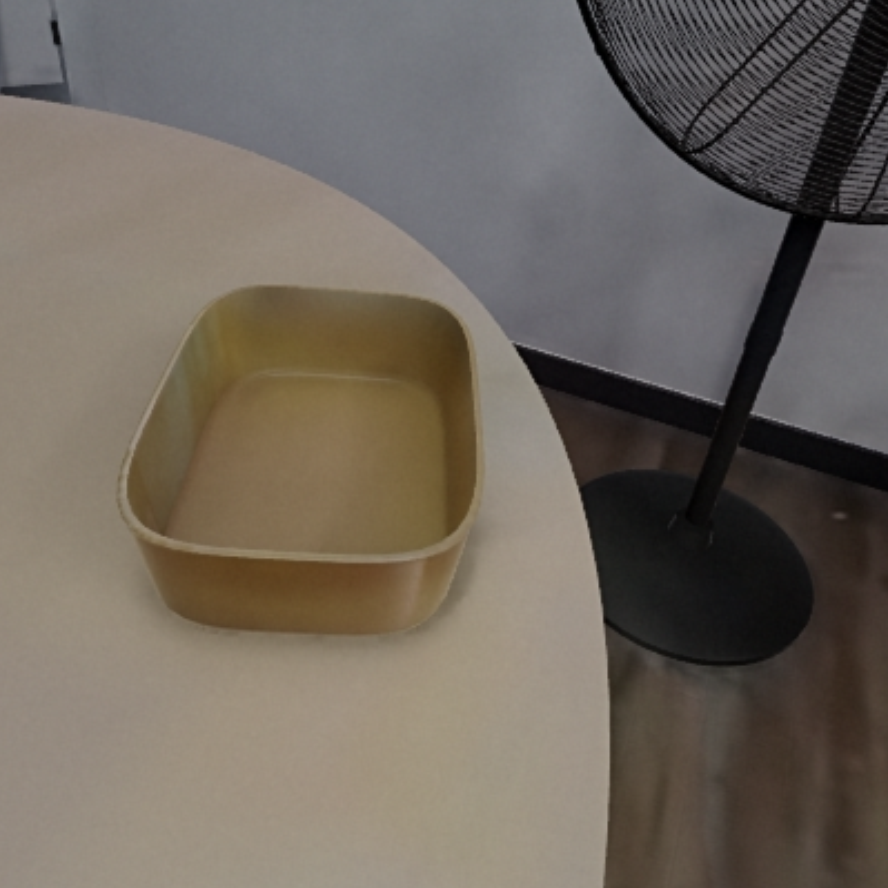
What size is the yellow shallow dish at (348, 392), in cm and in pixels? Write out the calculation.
True size ≈ 12.1 cm
Edges: (126, 447), (484, 474)
Apparent size = √((484 - 126)² + (474 - 447)²) = 359 px
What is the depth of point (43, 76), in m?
1.597
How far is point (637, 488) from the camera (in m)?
1.413
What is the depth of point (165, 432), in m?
0.292
